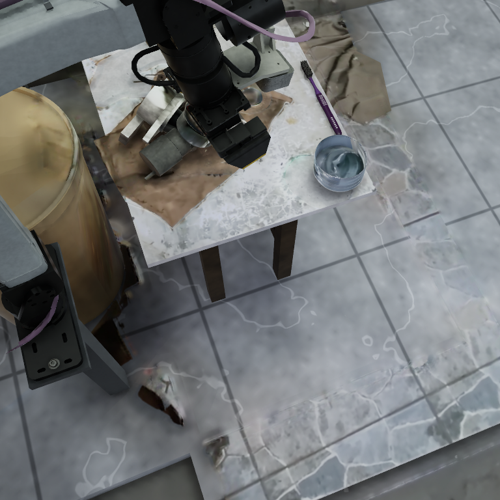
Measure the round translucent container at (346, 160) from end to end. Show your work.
Physical size ~ 9.8 cm
Edge pixels: (332, 190), (346, 136)
Apparent size = sqrt((346 - 332)**2 + (190 - 136)**2) = 56 px
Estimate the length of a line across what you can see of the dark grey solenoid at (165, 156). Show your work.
Physical size ~ 5.0 cm
Edge pixels: (153, 141), (172, 166)
Apparent size = sqrt((172 - 153)**2 + (166 - 141)**2) = 31 px
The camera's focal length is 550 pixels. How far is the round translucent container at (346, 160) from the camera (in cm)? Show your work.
Distance = focal length * physical size / apparent size = 550 * 9.8 / 56 = 96.2 cm
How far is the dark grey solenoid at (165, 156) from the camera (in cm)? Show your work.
Distance = focal length * physical size / apparent size = 550 * 5.0 / 31 = 88.7 cm
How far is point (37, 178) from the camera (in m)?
0.921
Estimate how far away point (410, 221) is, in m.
1.510
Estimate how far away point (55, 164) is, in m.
0.937
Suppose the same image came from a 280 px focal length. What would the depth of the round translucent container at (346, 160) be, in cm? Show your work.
Distance = focal length * physical size / apparent size = 280 * 9.8 / 56 = 49.0 cm
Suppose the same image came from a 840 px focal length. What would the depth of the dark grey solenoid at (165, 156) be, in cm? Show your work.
Distance = focal length * physical size / apparent size = 840 * 5.0 / 31 = 135.5 cm
